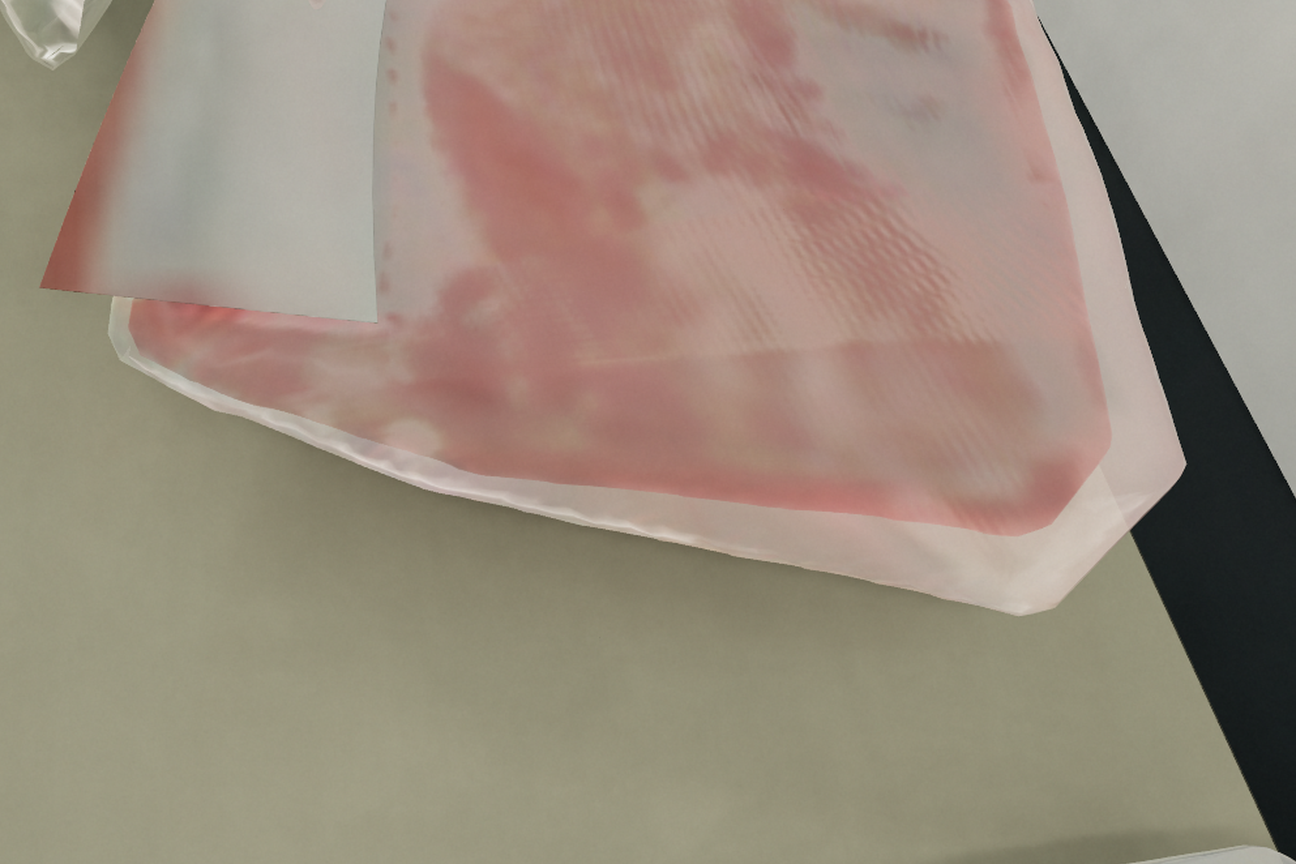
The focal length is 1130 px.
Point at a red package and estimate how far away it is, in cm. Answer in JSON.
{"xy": [574, 295], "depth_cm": 22.3}
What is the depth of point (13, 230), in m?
0.274
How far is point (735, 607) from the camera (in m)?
0.278
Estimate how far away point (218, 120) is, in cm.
22.0
